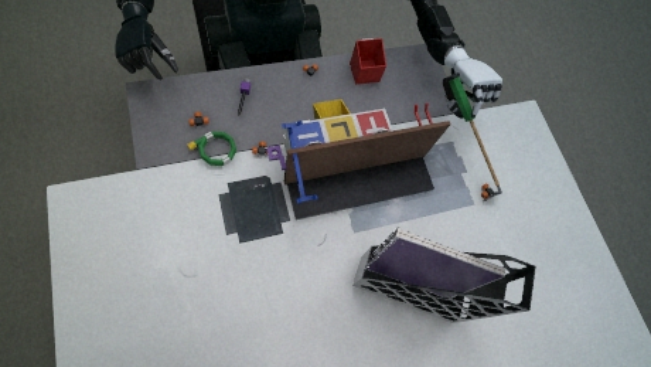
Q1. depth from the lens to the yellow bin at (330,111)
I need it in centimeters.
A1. 104 centimetres.

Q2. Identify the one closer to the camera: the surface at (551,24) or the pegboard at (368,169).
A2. The pegboard at (368,169).

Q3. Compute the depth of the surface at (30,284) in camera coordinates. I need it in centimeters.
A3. 156 centimetres.

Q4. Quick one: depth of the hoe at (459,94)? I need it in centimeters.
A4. 99 centimetres.

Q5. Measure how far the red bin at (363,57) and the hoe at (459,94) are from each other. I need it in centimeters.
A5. 32 centimetres.

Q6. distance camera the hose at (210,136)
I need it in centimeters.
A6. 104 centimetres.

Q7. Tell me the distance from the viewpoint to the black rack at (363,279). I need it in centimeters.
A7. 88 centimetres.

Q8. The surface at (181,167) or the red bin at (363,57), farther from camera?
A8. The red bin at (363,57).

